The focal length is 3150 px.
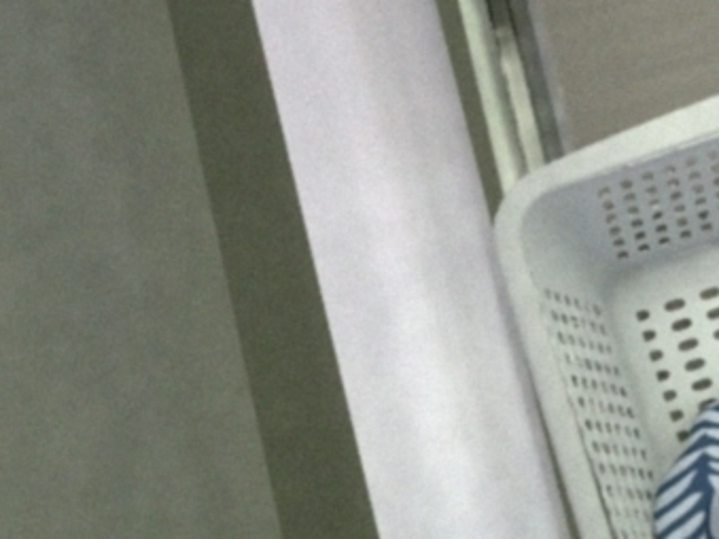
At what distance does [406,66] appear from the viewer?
1118 mm

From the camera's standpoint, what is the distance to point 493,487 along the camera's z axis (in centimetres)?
96.8

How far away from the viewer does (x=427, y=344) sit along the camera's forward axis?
0.829m

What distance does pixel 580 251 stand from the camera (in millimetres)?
1465

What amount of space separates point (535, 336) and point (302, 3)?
70.7 cm

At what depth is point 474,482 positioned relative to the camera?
0.875m

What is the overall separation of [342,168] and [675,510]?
2.510 ft

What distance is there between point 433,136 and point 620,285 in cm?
33.0

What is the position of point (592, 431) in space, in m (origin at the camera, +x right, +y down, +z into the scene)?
(0.104, 0.072, 1.405)

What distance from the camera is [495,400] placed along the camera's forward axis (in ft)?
3.716

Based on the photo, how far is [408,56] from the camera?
1.156 metres

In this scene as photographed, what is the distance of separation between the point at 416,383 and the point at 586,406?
2.185ft

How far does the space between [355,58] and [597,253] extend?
0.647 metres

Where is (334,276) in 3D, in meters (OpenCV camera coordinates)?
(-0.005, 0.001, 0.601)

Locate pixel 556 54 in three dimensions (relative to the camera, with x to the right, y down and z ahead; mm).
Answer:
(96, -105, 1536)

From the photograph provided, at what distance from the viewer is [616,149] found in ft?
4.633

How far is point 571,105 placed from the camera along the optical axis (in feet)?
5.016
